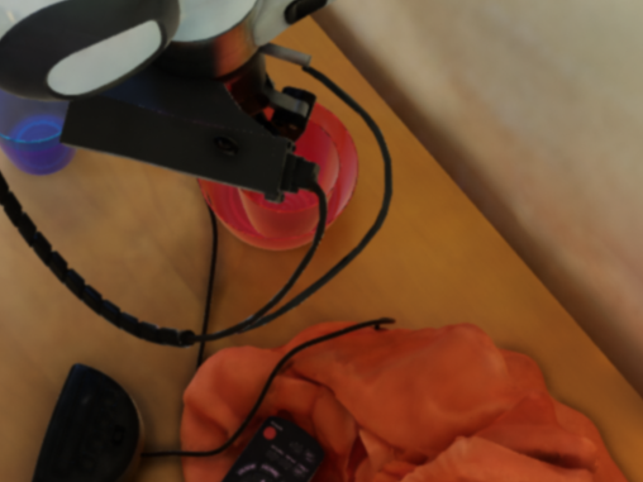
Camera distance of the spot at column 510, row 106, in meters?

about 1.3 m

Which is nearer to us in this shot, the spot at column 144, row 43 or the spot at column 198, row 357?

the spot at column 144, row 43

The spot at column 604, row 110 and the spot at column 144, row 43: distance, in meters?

about 0.3 m

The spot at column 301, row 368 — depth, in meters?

about 1.2 m

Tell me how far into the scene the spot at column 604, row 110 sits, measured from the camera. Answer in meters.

about 1.1 m

